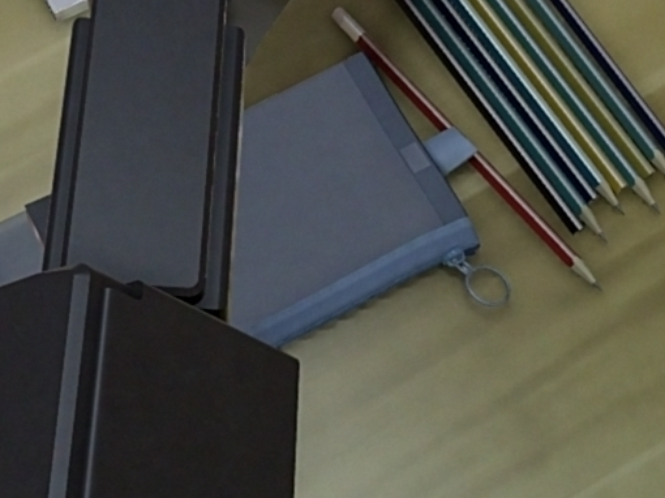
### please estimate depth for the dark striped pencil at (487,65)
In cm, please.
73.1

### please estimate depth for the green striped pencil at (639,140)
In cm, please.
72.1

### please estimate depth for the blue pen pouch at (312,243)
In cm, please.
69.6

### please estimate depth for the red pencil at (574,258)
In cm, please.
69.9

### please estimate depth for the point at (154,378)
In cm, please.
41.0

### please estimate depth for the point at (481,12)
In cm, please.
74.1

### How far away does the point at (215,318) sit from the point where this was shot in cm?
43.9

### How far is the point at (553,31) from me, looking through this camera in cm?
73.9

